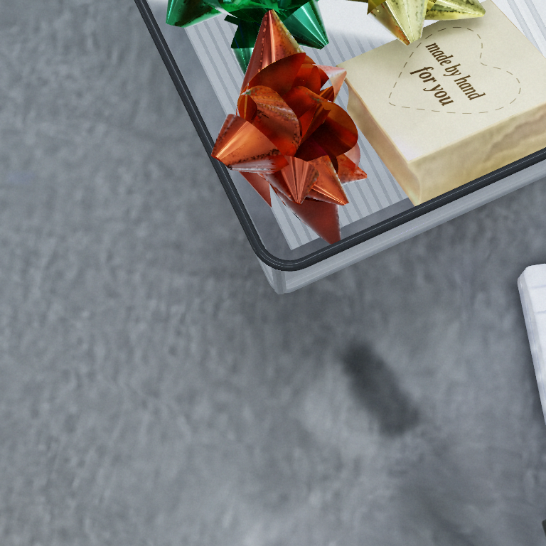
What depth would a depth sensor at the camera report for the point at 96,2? 46.7 cm.
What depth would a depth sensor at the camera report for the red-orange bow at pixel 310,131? 42.8 cm.
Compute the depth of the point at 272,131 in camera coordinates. 39.6 cm.
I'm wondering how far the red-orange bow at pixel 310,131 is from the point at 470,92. 4.5 cm.
